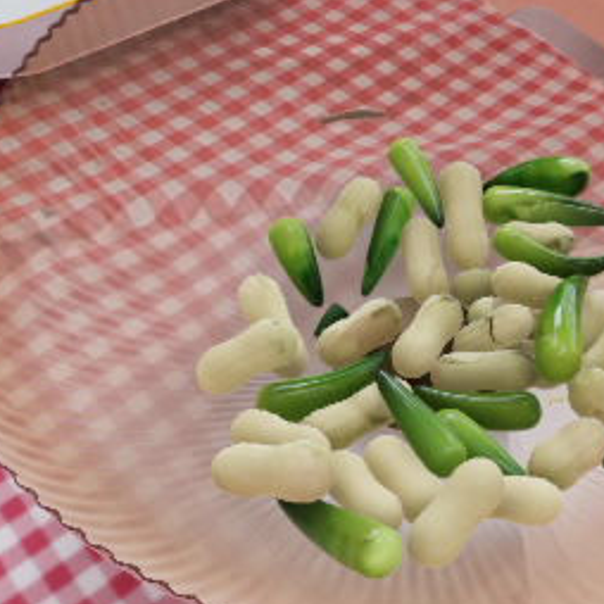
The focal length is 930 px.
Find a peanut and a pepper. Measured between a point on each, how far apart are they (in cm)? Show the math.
Peanut: at (267, 343), depth ≈ 29.5 cm
Pepper: at (286, 238), depth ≈ 33.3 cm
Offset in the image plane ≈ 4.0 cm
Depth offset = 33.3 - 29.5 = 3.8 cm
Total distance = √(offset in the image plane² + depth offset²) = √(4.0² + 3.8²) = 5.5 cm
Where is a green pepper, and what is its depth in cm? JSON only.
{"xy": [417, 426], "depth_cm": 28.8}
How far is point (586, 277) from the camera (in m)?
0.332
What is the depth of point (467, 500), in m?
0.263
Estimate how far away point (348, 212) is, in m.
0.342
